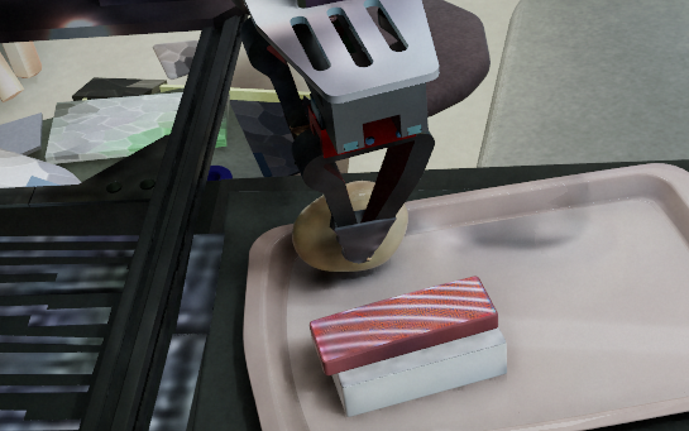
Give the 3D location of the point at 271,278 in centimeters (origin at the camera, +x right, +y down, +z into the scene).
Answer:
(-3.4, 3.0, 55.3)

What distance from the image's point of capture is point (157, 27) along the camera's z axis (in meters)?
0.71

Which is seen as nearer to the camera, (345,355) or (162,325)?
(345,355)

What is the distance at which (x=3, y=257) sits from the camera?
0.60 m

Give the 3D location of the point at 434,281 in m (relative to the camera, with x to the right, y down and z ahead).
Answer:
(0.042, 0.031, 0.549)

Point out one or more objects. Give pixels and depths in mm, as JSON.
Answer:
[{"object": "small white block", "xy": [427, 373], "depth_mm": 487}]

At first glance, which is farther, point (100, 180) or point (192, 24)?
point (192, 24)

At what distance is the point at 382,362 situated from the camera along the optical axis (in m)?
0.49

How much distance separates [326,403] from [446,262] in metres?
0.10

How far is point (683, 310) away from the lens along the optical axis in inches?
20.41

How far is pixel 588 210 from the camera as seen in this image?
0.57 m

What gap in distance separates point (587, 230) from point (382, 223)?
0.12 meters

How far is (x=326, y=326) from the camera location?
0.49 metres

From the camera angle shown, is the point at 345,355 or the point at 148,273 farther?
the point at 148,273

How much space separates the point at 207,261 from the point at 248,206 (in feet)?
0.14

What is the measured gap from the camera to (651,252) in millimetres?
547

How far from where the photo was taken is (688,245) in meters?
0.55

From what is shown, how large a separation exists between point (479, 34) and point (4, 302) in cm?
56.3
